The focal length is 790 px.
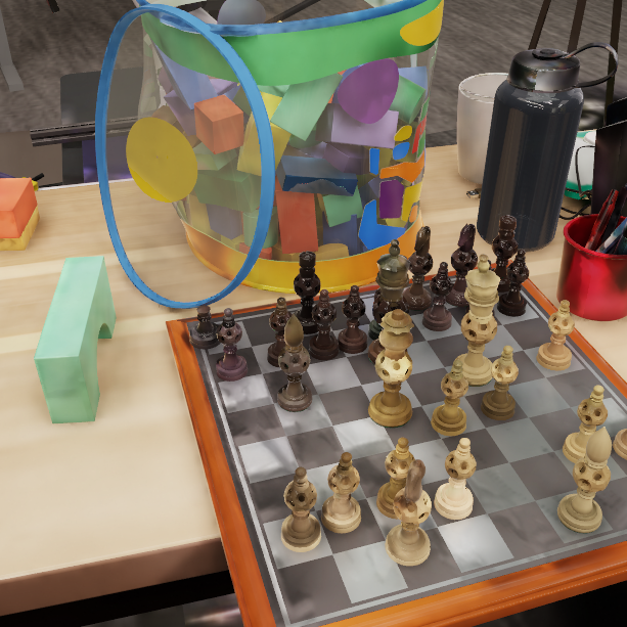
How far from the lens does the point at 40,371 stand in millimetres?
640

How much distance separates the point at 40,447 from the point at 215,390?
0.151m

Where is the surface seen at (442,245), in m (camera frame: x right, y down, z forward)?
(0.148, -0.077, 0.907)

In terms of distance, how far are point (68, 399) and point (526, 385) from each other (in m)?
0.391

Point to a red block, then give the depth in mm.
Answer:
(19, 200), 887 mm

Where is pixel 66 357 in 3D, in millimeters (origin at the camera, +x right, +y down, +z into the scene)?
(-198, 35, 633)

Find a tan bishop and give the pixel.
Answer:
(576,514)

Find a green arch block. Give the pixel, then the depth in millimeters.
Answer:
(72,301), 693 millimeters

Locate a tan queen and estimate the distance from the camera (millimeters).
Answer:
(384,405), 646 millimeters

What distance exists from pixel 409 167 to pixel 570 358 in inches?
10.06

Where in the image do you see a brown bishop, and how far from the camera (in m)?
(300,360), 0.633 m

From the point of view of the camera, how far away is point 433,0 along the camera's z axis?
0.708m

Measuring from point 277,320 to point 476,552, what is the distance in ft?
0.828

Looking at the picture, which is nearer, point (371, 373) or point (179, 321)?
point (371, 373)

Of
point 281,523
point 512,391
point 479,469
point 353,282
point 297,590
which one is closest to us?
point 297,590

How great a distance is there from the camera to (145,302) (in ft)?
2.688

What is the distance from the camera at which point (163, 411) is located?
68.8 cm

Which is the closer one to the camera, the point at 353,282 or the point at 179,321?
the point at 179,321

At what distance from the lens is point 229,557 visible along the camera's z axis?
1.806 feet

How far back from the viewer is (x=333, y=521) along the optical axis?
0.557 m

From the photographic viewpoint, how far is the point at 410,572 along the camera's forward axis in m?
0.535

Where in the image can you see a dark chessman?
(420, 258)

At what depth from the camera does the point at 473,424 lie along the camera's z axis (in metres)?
0.648
